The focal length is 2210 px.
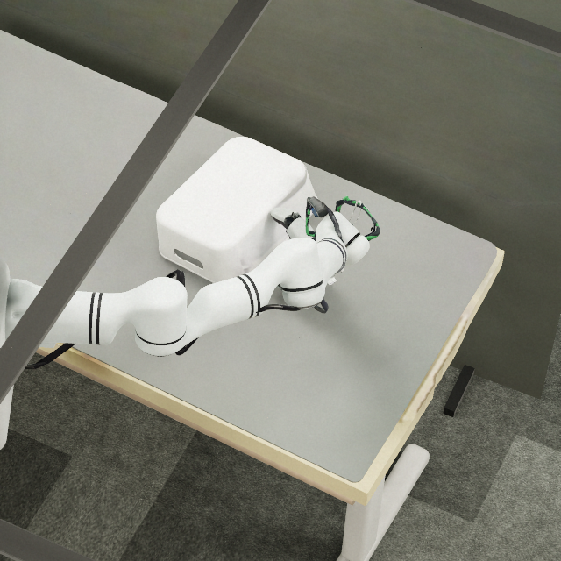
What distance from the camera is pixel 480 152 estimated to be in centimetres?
437.9

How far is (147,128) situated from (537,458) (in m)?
1.18

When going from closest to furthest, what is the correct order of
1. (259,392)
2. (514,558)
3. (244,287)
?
(244,287)
(259,392)
(514,558)

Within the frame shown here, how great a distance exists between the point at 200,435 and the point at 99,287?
828mm

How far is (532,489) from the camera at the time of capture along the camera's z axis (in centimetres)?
476.8

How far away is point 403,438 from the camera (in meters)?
3.92

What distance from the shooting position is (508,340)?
4798mm

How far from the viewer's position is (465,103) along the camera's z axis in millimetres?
4291

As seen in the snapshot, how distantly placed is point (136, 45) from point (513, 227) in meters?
0.86

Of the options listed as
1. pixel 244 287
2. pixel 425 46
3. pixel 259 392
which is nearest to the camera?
pixel 244 287

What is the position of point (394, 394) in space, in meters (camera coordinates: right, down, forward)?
(0.203, 0.204, 3.955)

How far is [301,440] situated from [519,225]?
85.0cm

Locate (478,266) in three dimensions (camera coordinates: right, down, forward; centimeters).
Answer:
(37.0, -2.7, 413.8)

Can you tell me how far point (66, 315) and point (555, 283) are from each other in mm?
1439

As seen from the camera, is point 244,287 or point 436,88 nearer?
point 244,287

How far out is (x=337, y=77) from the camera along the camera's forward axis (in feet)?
14.40

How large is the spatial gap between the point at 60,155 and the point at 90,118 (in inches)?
4.33

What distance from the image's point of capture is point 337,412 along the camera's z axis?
392.8 centimetres

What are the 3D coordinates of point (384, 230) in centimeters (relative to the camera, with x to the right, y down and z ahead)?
(19.6, -9.5, 418.1)

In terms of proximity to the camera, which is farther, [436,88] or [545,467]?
[545,467]

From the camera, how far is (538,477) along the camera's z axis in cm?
478.8

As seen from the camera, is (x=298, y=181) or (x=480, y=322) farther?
(x=480, y=322)

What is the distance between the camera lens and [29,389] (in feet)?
16.00
